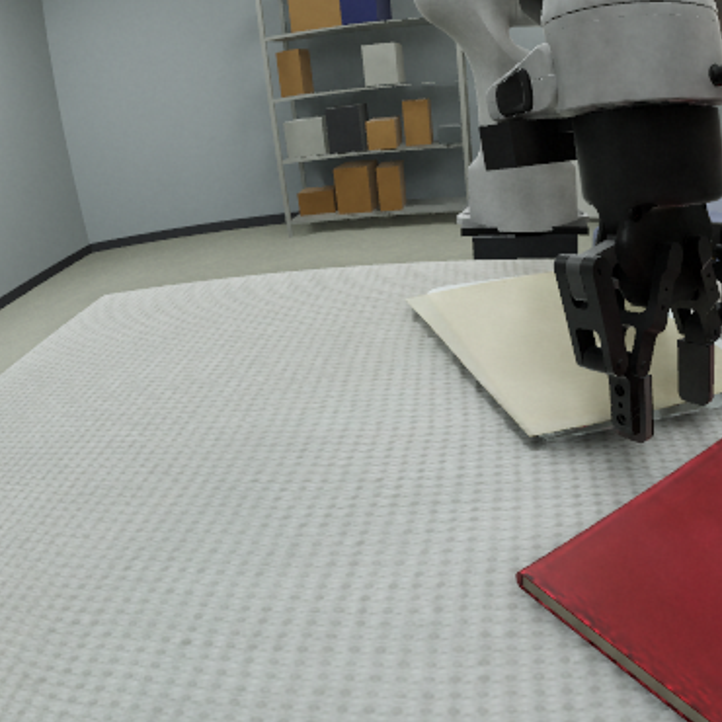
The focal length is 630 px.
(1) Point (x=713, y=685) — depth in m?
Solution: around 0.183 m
(2) Which has the lower depth value, point (x=414, y=535) or point (x=69, y=395)?
Solution: point (x=414, y=535)
(3) How far back from the lens is point (x=16, y=518) in m?
Solution: around 0.368 m
(4) Estimate how far from the lens point (x=252, y=459) is. I need it in m.
Solution: around 0.392 m
